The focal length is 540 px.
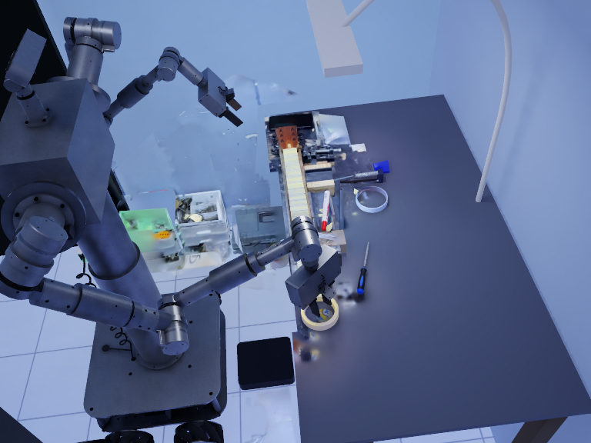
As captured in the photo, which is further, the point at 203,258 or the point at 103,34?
the point at 203,258

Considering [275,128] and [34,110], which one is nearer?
[34,110]

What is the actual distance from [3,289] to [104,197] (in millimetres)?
430

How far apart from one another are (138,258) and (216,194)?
1032mm

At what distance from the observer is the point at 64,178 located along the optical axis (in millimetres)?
1182

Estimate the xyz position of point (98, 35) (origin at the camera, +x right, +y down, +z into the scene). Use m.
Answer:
(-0.538, -0.508, 1.477)

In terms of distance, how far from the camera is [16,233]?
102.7 cm

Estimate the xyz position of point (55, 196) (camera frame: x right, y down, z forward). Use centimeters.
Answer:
(-50.6, -5.3, 113.7)

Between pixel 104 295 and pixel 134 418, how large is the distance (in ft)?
3.660

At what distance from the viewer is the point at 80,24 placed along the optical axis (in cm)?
147.4

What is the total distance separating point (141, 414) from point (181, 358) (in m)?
0.259

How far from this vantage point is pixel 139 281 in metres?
1.648

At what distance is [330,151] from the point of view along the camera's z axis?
1820mm

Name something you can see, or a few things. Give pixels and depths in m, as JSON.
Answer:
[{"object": "whitish plastic crate", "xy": [211, 224], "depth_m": 2.496}, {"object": "yellow masking tape roll", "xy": [311, 326], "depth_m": 1.424}]

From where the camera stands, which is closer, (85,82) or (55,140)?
(55,140)

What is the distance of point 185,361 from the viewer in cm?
199.9

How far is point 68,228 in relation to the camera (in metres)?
1.154

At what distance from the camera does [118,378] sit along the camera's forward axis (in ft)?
6.476
